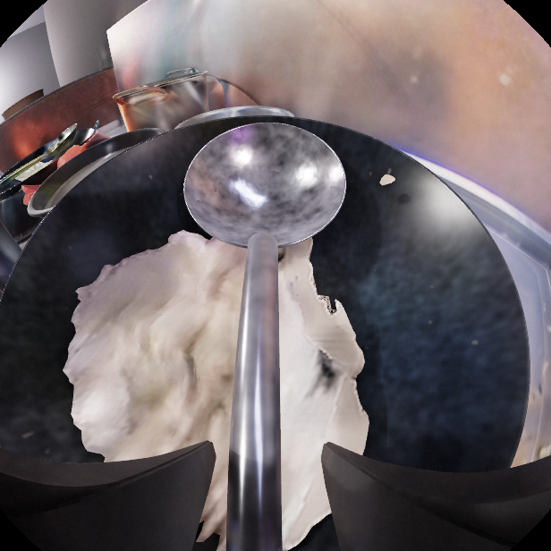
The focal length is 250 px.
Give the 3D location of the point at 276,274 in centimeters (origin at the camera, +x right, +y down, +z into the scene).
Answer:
(0.1, -0.1, 13.7)

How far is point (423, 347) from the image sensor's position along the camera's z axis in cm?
14.5

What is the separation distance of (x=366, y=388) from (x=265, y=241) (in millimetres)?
119

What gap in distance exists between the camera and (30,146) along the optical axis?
1.740 feet

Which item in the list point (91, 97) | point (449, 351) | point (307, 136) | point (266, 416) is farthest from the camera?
point (91, 97)

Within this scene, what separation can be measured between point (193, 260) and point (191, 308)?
1.92 inches

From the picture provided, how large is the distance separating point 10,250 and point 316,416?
408mm

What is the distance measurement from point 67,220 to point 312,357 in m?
0.237

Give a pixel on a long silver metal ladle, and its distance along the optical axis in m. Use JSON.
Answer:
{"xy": [267, 213], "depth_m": 0.207}

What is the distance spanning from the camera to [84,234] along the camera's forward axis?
17.6 centimetres

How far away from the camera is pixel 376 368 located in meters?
0.156

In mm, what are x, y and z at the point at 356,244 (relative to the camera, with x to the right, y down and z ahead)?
(70, -27, 207)

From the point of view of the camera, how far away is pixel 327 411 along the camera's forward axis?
0.137 meters

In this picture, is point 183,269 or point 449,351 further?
point 183,269

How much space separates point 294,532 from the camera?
0.076 metres

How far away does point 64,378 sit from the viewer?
12.2 cm

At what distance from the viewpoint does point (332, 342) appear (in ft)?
0.515
